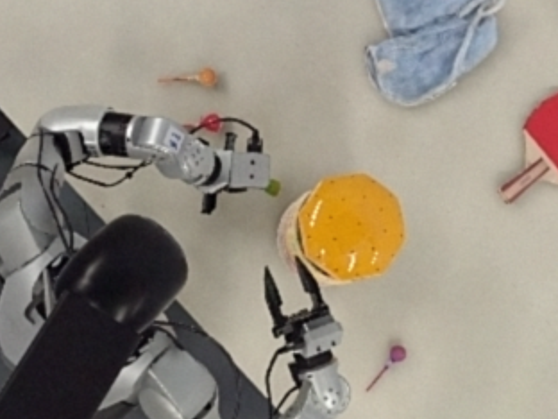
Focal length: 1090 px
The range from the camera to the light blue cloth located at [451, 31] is 1.73m.
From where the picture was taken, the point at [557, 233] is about 1.78m away.
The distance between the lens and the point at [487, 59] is 1.79m.
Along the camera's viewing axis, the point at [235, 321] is 1.65m out.
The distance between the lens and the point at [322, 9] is 1.74m.
